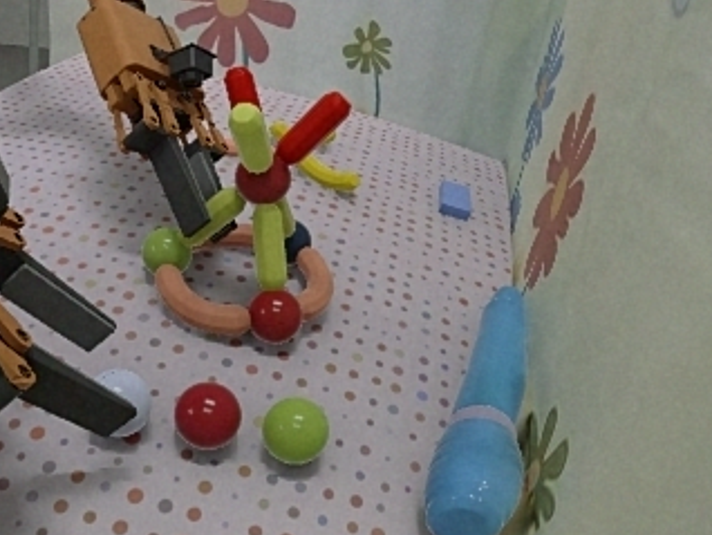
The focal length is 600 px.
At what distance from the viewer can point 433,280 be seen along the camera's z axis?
49.2 centimetres

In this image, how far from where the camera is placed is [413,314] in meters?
0.44

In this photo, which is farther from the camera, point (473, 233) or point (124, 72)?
point (473, 233)

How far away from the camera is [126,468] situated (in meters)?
0.26

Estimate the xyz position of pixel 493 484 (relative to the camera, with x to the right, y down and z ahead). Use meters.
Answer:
(0.069, 0.100, 0.268)

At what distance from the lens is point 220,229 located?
1.258ft

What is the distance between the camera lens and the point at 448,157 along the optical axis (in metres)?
0.75

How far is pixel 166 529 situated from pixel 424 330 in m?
0.24

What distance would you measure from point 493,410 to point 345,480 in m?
0.09

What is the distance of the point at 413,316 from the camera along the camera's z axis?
44.2cm

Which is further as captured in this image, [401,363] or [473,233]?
[473,233]

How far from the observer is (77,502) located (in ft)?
0.79

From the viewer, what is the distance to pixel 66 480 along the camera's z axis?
0.812 ft

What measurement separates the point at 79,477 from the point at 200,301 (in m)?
0.14

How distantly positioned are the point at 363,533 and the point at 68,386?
161mm

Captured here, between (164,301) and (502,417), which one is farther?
(164,301)

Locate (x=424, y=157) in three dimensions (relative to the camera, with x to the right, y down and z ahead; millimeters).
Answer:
(86, -135, 727)
